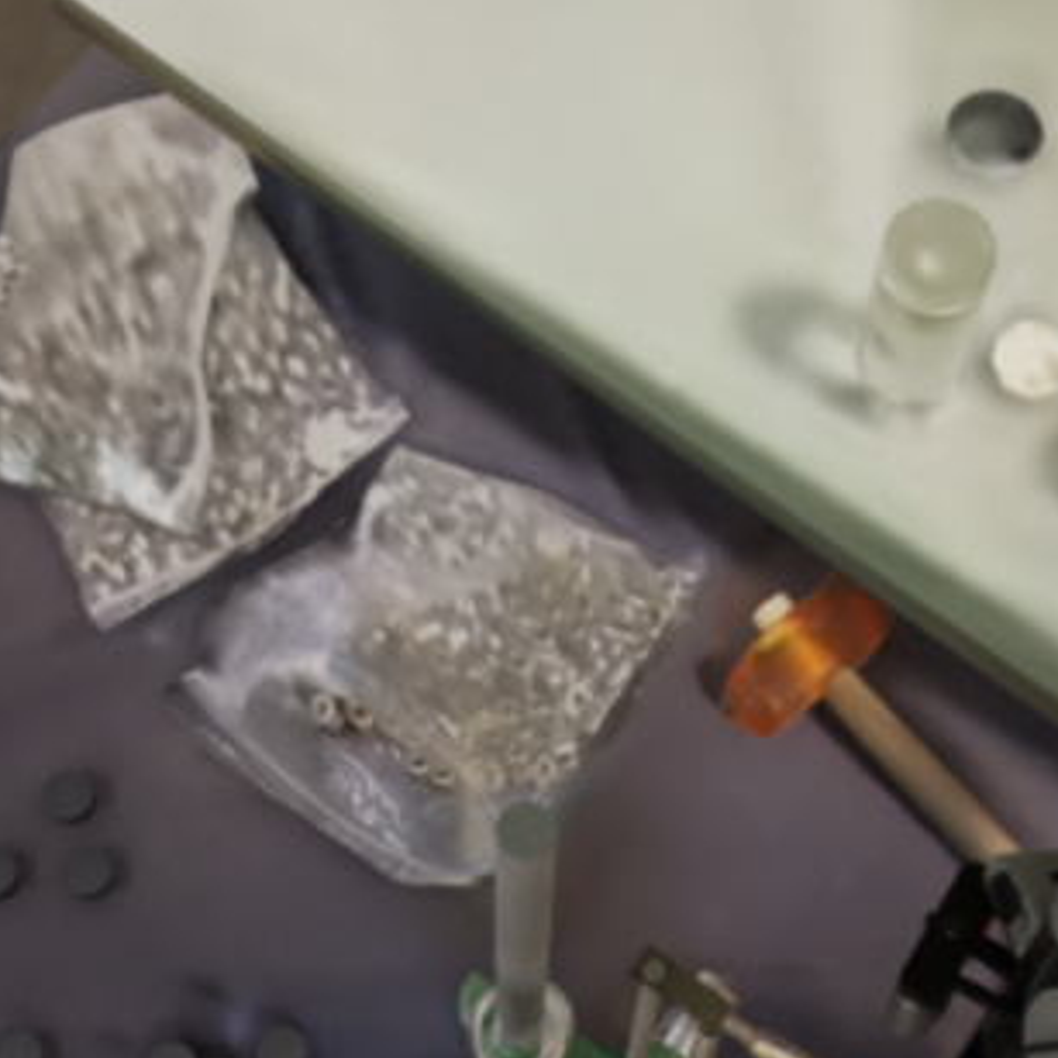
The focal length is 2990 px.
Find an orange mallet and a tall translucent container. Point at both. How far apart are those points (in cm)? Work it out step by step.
Orange mallet: pixel (780, 690), depth ~ 200.3 cm
Tall translucent container: pixel (935, 318), depth ~ 183.0 cm
Gap in the image plane ~ 25.0 cm
Depth gap = 200.3 - 183.0 = 17.3 cm
Straight-line distance = sqrt(gap in the image plane**2 + depth gap**2) = sqrt(25.0**2 + 17.3**2) = 30.4 cm
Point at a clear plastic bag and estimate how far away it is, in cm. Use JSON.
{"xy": [36, 394], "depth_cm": 208.6}
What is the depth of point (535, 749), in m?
2.028
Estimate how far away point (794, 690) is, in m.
2.007
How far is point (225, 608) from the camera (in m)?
2.068
